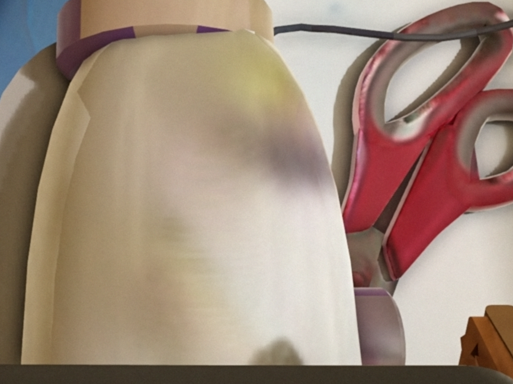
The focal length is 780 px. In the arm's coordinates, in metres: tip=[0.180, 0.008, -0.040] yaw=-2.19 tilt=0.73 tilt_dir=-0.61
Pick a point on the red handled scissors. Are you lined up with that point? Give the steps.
Red handled scissors: pixel (457, 178)
Spot straight below the gripper: (174, 353)
Offset right in the image ≈ 0.119 m
Offset up in the image ≈ 0.070 m
Image right, in the arm's axes = (cos(yaw), sin(yaw)) = (cos(-2.19), sin(-2.19)) = (-0.580, -0.814)
Image up, in the arm's axes = (-sin(yaw), cos(yaw)) = (0.814, -0.580)
Move = offset right × image right + offset up × image up = 0.119 × (-0.580, -0.814) + 0.070 × (0.814, -0.580) = (-0.012, -0.137) m
Target = tip + move = (0.180, 0.008) + (-0.012, -0.137) = (0.168, -0.129) m
Distance to move = √((-0.012)² + (-0.137)²) = 0.138 m
Lined up (within 0.02 m)? 0.138 ≥ 0.02, so no
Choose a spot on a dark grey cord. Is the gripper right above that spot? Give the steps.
Dark grey cord: pixel (432, 39)
Spot straight below the gripper: (174, 353)
Offset right in the image ≈ 0.115 m
Offset up in the image ≈ 0.130 m
Image right, in the arm's axes = (cos(yaw), sin(yaw)) = (cos(-2.19), sin(-2.19)) = (-0.580, -0.814)
Image up, in the arm's axes = (-sin(yaw), cos(yaw)) = (0.814, -0.580)
Move = offset right × image right + offset up × image up = 0.115 × (-0.580, -0.814) + 0.130 × (0.814, -0.580) = (0.039, -0.169) m
Target = tip + move = (0.180, 0.008) + (0.039, -0.169) = (0.219, -0.161) m
Distance to move = √(0.039² + (-0.169)²) = 0.173 m
Lined up (within 0.02 m)? 0.173 ≥ 0.02, so no
